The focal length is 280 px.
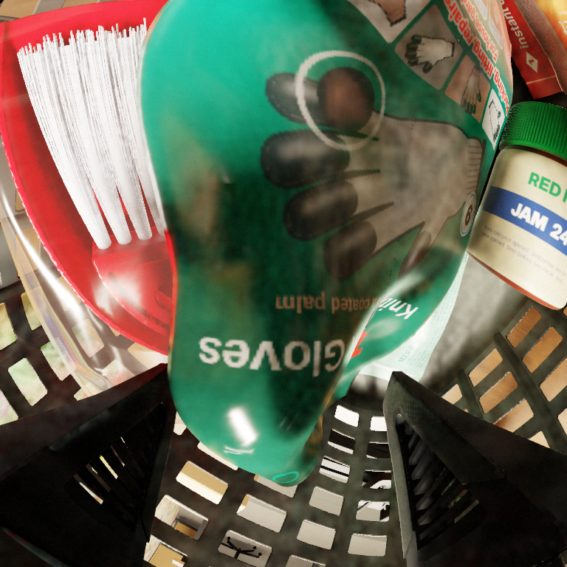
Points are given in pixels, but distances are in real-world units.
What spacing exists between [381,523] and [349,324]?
14.1 cm

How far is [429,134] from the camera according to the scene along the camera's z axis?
77 mm

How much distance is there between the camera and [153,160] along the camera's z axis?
0.174 ft

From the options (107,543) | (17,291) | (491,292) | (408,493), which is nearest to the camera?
(107,543)

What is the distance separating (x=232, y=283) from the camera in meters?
0.06

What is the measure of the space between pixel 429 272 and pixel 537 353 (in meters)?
0.20

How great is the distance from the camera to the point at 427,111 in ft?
0.24

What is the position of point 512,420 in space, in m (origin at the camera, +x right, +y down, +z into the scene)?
(0.242, 0.145, 0.205)

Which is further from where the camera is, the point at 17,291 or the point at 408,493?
the point at 17,291

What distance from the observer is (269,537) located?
3.99 inches

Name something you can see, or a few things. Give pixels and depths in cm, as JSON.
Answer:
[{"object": "red narrow packet", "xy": [538, 88], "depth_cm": 9.0}]

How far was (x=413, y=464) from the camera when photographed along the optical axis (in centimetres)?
6.8

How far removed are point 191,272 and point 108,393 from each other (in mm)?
39

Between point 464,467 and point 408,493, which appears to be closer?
point 464,467

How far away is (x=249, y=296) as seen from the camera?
0.06 m

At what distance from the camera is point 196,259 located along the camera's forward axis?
64mm

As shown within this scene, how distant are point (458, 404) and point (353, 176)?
0.16 meters

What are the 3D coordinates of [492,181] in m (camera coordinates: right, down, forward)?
(0.101, -0.049, 0.104)
